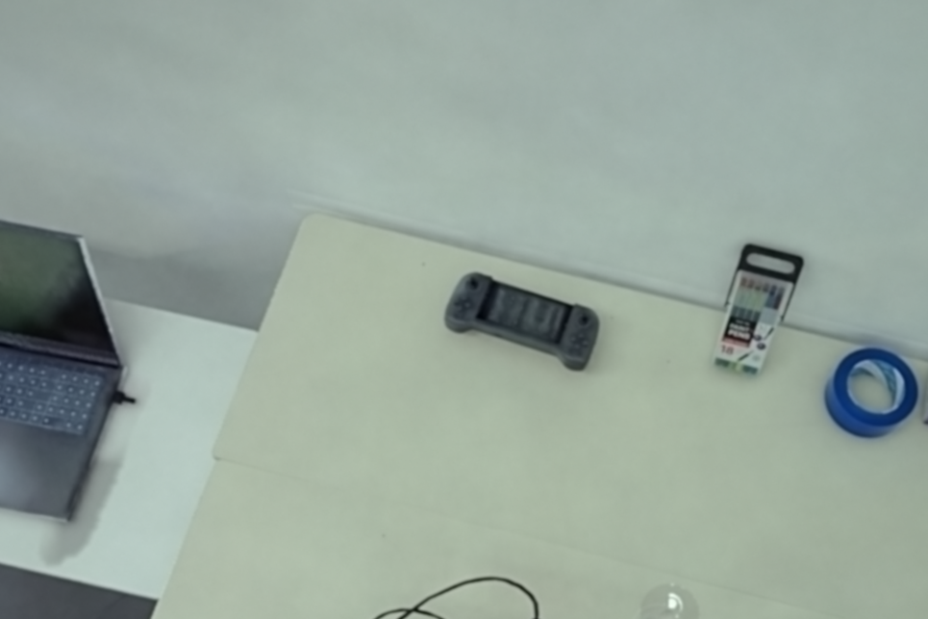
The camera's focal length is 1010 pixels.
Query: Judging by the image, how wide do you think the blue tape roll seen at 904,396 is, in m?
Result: 0.13
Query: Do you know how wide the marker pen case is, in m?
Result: 0.08
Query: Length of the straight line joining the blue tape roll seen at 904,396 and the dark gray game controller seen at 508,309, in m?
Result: 0.56
